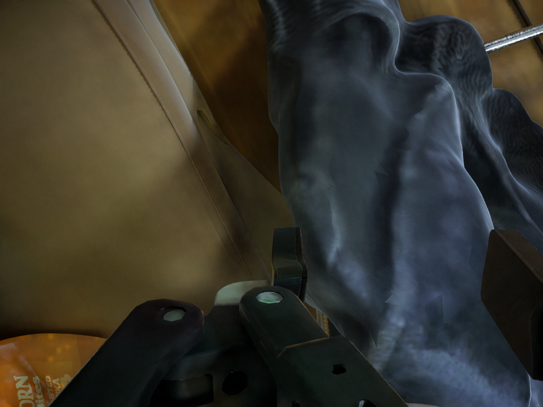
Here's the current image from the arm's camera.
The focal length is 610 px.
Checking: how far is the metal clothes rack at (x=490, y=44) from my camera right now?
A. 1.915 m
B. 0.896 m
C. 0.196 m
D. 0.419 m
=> B.
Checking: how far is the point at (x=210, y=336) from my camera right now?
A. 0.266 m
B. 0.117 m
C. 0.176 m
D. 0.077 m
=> B.
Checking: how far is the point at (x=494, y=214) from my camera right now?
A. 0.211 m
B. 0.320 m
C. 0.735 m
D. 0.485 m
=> C.
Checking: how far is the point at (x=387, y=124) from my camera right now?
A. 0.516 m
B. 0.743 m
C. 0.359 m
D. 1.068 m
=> A.
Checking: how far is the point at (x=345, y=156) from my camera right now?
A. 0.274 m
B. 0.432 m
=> B.
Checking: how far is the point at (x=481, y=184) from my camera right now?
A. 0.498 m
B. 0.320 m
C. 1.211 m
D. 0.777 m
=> D.
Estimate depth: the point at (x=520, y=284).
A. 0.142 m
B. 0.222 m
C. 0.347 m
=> A.
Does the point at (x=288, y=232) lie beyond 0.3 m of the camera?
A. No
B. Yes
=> A.
